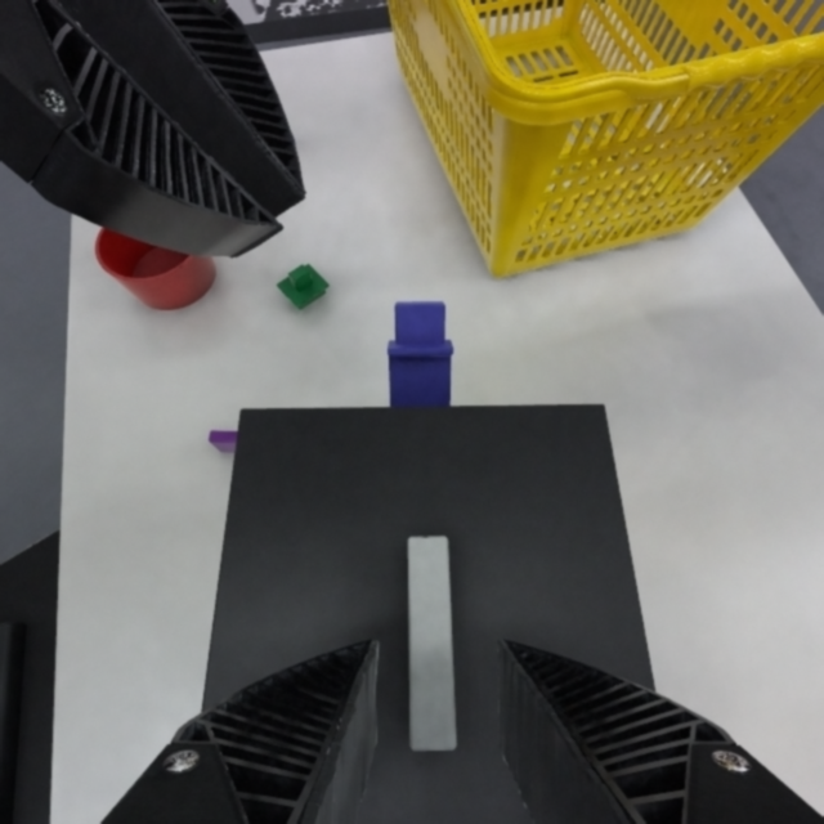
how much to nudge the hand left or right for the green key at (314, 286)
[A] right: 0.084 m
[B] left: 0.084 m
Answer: [B]
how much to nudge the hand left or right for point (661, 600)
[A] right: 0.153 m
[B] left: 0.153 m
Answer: [A]
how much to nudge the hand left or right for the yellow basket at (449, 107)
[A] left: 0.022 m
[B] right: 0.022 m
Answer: [B]
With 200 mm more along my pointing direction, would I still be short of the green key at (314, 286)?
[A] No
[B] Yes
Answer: [B]
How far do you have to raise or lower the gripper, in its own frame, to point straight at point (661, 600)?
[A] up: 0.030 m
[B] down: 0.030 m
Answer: [B]
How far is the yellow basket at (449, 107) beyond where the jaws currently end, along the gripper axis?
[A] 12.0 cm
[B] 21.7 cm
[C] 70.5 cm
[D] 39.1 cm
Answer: [B]
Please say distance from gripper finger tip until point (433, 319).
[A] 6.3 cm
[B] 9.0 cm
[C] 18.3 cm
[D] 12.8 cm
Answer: [D]
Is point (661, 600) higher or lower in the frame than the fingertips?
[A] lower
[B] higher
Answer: [B]
